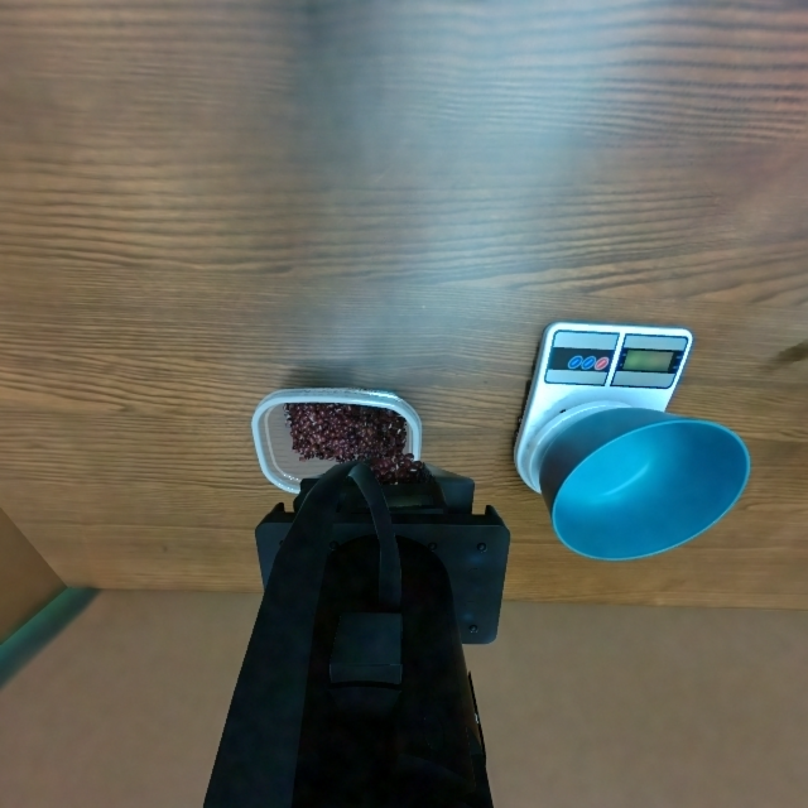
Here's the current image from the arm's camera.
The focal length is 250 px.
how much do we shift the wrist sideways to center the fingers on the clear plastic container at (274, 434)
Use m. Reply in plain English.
Approximately 0.128 metres left.
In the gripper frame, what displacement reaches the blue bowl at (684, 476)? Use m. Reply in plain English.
The TCP reaches the blue bowl at (684, 476) after a tool-frame translation of 0.304 metres right, 0.036 metres down and 0.050 metres forward.
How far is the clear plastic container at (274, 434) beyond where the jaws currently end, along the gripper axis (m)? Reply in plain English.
0.058 metres more.
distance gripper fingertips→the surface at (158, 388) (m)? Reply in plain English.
It measures 0.311 metres.
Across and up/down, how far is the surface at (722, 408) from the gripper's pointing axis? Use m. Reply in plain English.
In the gripper's frame, pointing the fingers straight at the surface at (722, 408) calls for a shift of 0.403 metres right and 0.021 metres up.
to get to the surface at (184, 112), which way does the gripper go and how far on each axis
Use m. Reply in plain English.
The move is 0.171 metres left, 0.281 metres up and 0.069 metres forward.
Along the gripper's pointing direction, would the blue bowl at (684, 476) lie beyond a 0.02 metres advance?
Yep
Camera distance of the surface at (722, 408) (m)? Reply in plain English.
0.306 metres.
